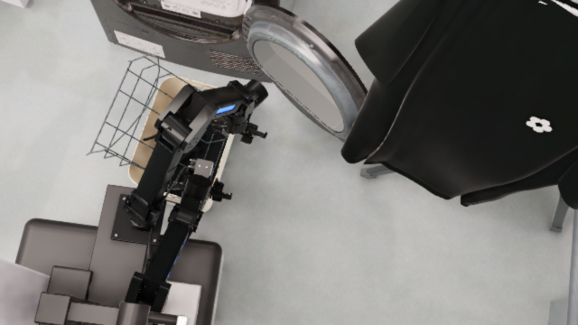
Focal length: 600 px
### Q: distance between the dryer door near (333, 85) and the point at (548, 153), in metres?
0.54

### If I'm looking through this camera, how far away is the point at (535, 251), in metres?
1.98

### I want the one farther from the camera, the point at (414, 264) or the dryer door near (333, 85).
point at (414, 264)

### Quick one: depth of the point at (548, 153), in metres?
1.10

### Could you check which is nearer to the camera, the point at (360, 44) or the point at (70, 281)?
point at (360, 44)

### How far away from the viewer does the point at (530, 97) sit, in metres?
1.00

